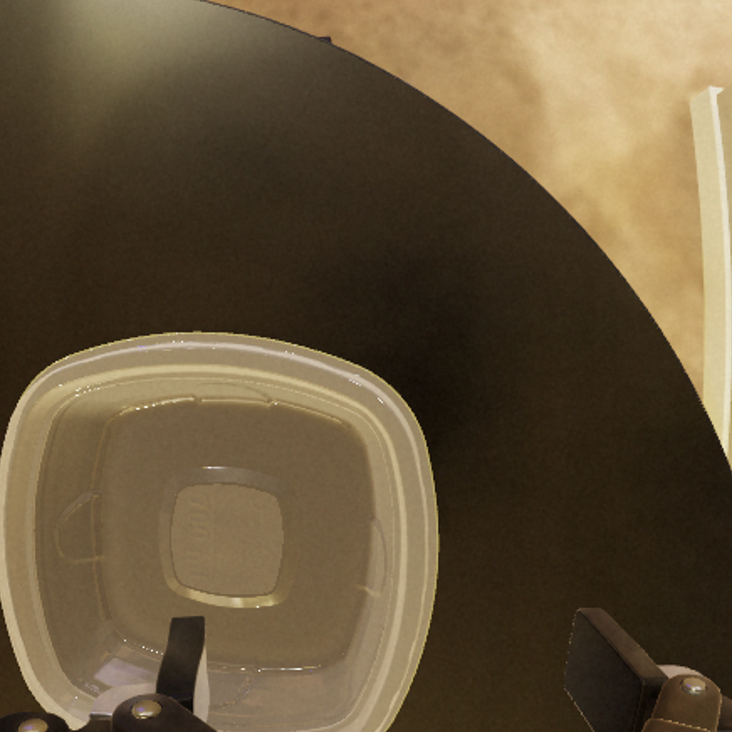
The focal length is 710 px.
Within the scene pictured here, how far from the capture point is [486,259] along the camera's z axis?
299 mm

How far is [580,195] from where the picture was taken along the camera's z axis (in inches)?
41.02

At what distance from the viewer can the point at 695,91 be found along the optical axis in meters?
1.032

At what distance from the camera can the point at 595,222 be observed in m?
1.042

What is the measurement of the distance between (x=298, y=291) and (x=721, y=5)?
1.139 metres

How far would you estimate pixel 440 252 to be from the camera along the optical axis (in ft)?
0.982

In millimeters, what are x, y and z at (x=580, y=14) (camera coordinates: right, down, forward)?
(350, -579, 1036)

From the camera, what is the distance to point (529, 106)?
41.03 inches

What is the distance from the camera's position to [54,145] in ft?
0.996

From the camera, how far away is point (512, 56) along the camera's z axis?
104.1 centimetres

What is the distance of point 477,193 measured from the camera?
0.979ft

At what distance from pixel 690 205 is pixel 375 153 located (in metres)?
0.908

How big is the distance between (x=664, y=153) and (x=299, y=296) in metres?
0.941

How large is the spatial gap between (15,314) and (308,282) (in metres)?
0.137

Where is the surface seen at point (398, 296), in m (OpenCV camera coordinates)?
(0.014, -0.029, 0.300)

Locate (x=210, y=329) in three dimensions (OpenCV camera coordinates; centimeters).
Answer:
(-6.6, -1.7, 30.3)

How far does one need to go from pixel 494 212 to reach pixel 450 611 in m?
0.174
